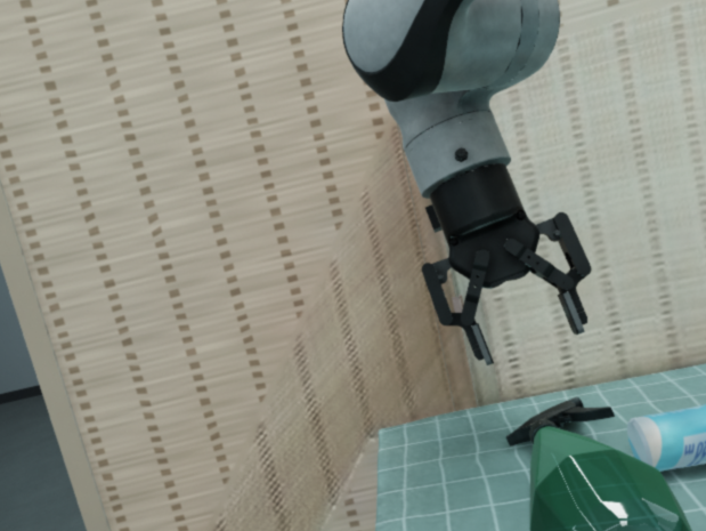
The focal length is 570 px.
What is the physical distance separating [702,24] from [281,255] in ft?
1.804

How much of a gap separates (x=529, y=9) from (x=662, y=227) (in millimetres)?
370

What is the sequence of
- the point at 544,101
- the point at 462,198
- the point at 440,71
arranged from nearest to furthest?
1. the point at 440,71
2. the point at 462,198
3. the point at 544,101

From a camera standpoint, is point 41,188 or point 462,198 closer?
point 462,198

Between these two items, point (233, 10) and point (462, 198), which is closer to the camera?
point (462, 198)

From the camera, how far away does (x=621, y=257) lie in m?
0.680

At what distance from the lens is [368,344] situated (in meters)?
0.715

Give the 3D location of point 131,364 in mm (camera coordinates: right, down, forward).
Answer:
(-278, 125, 713)

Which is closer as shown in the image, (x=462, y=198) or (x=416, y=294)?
(x=462, y=198)

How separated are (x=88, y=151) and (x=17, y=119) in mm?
88

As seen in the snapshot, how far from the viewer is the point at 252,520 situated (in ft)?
2.446

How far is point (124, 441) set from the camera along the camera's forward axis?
0.725 meters

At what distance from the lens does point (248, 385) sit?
0.723 meters

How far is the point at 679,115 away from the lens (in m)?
0.653

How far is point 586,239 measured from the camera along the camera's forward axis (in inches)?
26.83

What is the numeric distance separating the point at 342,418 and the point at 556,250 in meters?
0.338

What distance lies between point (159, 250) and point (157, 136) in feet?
0.451

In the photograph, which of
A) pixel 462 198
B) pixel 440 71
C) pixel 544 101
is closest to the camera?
pixel 440 71

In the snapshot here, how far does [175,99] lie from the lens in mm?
676

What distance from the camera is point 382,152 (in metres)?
0.687

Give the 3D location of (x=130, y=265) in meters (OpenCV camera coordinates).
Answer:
(-0.274, 0.000, 0.698)

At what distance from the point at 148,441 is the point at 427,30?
1.982 feet

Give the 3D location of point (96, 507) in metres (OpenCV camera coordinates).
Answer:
(-0.330, 0.311, 0.731)
